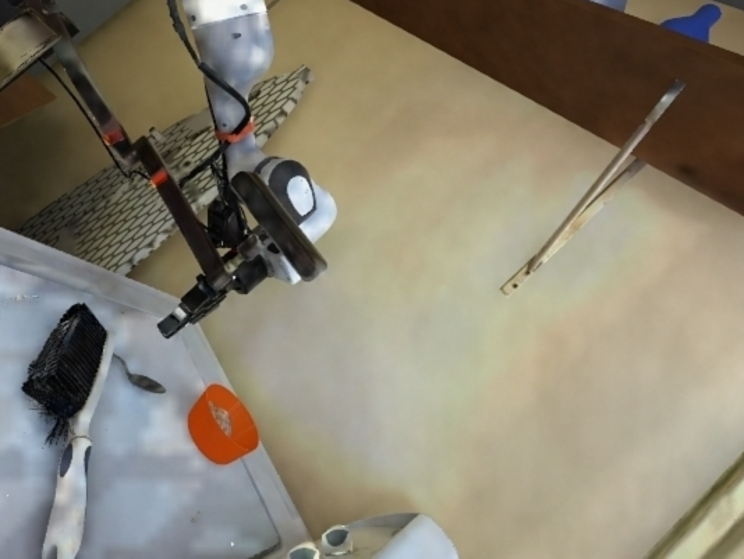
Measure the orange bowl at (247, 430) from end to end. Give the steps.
Actual size ≈ 10.4 cm
Edge pixels: (200, 396), (241, 457)
Size in pixels = sqrt((241 - 200)^2 + (457 - 396)^2) = 73 px
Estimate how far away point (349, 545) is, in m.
0.51
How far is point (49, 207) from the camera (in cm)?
120.1
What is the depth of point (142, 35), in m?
1.66
